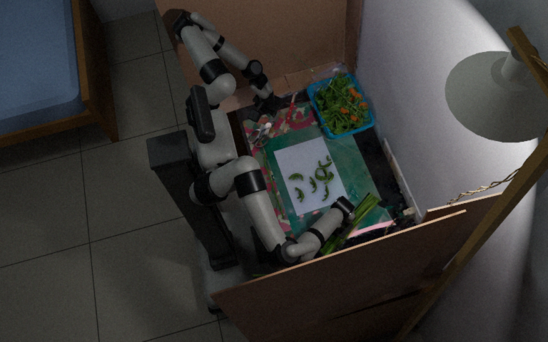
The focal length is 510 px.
The green orange plant seen at [362, 107] lies at roughly 2.0 m from the camera.
Taking the green mat seen at [362, 177] as the reference, the spot at pixel [23, 240] is farther away by 0.8 m.
Of the blue plastic basket seen at [312, 88] and the spot at pixel [439, 293], the one nearer the lens is the spot at pixel [439, 293].
Measured in 3D, the distance from the spot at pixel [19, 290] to the white sheet seen at [288, 158] is 1.7 m.
The estimated depth of the white sheet seen at [288, 158] from the camera is 2.1 m.
